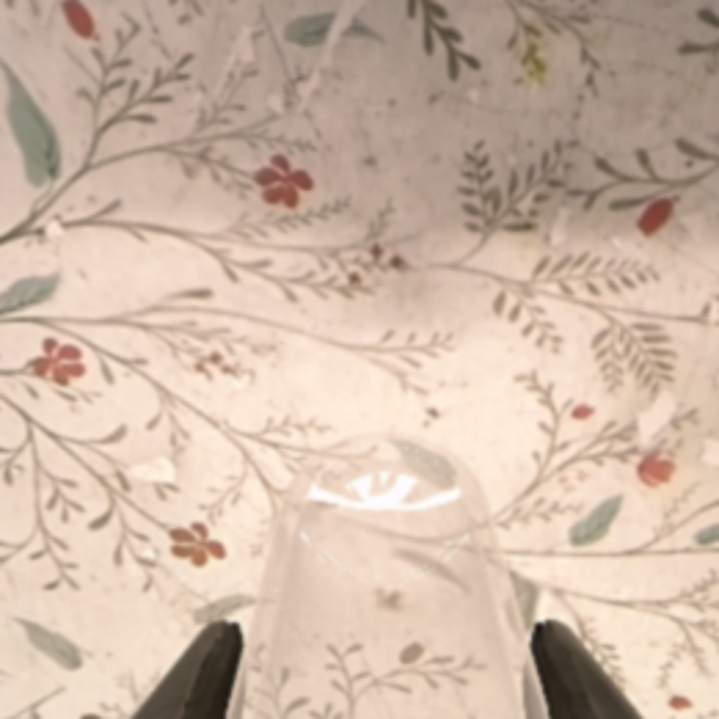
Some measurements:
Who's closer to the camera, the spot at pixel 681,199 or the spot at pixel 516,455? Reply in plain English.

Checking the spot at pixel 681,199 against the spot at pixel 516,455, the one with less depth is the spot at pixel 681,199.

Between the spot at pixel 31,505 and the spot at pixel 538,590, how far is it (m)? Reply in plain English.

As the crow flies, the spot at pixel 538,590 to the spot at pixel 31,505 is 0.176 meters.

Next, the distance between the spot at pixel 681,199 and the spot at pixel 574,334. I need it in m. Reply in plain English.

Measured in 3D, the distance from the spot at pixel 681,199 to the spot at pixel 574,334 is 0.046 meters.

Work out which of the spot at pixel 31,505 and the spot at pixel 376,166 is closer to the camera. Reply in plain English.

Measured from the camera, the closer of the spot at pixel 31,505 and the spot at pixel 376,166 is the spot at pixel 376,166.

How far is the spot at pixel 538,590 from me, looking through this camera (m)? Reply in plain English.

Measured from the camera, the spot at pixel 538,590 is 0.219 meters away.

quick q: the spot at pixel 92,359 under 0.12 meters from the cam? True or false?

False.

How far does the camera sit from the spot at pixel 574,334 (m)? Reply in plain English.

Looking through the camera, the spot at pixel 574,334 is about 0.188 meters away.

